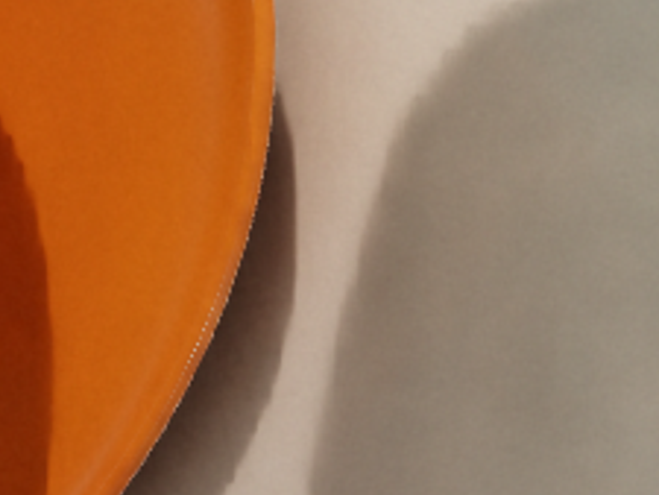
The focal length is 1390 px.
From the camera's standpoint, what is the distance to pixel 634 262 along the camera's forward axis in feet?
0.671

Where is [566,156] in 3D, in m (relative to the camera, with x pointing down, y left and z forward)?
(-0.014, -0.036, 0.208)

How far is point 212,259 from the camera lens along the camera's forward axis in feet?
0.694

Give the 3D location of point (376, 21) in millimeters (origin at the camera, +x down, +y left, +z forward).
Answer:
(-36, -8, 220)

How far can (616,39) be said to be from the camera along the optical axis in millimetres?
205

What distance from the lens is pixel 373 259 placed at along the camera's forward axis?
0.221 meters

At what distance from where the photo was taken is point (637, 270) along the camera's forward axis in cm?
20.4

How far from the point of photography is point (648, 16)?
20.3 cm

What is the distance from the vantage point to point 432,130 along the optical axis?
0.711 feet

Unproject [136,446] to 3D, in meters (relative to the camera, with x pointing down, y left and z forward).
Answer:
(0.031, 0.030, 0.219)

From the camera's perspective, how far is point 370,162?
22.1 cm

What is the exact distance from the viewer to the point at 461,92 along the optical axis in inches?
8.45
